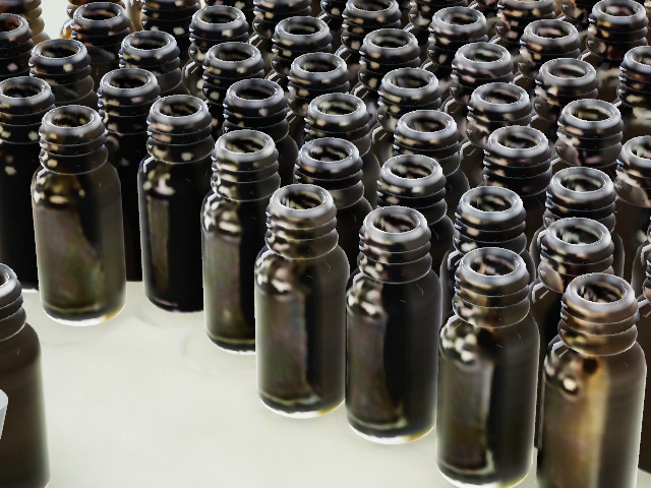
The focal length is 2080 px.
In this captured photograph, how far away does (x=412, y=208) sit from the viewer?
1.696 feet

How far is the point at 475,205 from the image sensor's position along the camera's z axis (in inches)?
20.12

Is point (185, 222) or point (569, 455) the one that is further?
point (185, 222)

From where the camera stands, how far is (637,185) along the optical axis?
526 millimetres

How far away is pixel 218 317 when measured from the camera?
21.57 inches

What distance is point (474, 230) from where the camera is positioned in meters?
0.50

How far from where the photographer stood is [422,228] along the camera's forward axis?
1.622ft

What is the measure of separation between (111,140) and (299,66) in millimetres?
55

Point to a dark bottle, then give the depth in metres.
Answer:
(473,334), 0.481 metres

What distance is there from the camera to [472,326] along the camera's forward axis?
48.2 centimetres

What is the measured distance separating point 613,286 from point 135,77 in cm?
16.0

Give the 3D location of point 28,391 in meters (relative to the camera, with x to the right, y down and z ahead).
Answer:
(-0.069, 0.034, 0.483)

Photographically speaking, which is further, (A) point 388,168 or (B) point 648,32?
(B) point 648,32

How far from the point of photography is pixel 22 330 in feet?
1.58

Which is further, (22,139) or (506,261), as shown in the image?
(22,139)

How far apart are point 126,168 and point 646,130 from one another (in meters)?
0.14

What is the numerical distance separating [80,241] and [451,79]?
0.12 meters

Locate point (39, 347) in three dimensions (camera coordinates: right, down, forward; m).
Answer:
(-0.067, 0.024, 0.485)
